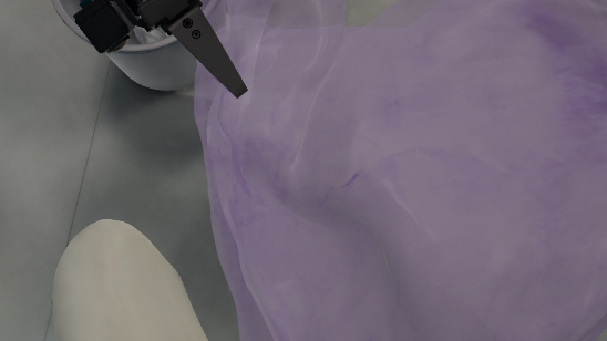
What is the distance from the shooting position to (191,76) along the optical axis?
0.995 m

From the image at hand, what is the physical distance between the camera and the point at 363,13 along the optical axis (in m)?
0.587

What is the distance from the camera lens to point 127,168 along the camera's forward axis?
101.5 cm

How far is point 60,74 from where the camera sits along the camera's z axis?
1039mm

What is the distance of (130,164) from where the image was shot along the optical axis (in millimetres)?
1016

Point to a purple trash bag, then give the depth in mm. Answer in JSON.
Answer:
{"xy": [553, 169], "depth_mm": 505}

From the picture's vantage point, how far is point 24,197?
1003 millimetres
